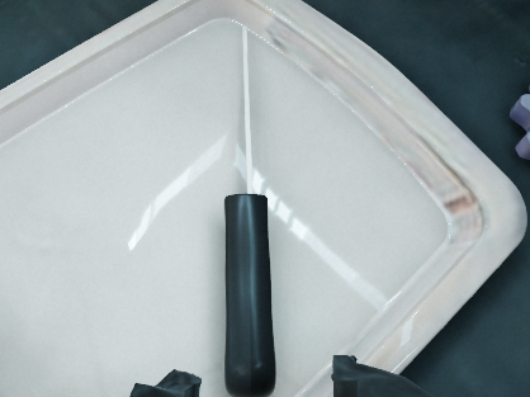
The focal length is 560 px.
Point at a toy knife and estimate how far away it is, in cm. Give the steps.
Pixel: (251, 327)
Opposite edges: (224, 213), (267, 213)
Span in the image = 267 - 224 = 43 px
True span ≈ 1.2 cm
Distance = focal length · true span / span in the image = 560 · 1.2 / 43 = 15.6 cm
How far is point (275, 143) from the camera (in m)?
0.19
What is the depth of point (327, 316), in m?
0.16
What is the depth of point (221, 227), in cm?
17.7
